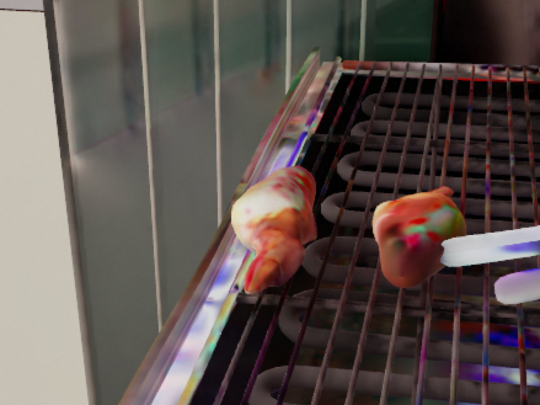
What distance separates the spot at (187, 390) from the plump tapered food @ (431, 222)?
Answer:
19.3 centimetres.
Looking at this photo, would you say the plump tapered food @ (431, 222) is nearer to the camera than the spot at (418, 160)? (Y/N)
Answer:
Y.
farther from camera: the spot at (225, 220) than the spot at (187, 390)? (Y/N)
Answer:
Y.
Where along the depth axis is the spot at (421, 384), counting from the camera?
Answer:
53.9 centimetres.
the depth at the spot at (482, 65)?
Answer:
109.1 centimetres.
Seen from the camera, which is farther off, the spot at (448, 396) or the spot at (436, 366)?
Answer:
The spot at (436, 366).
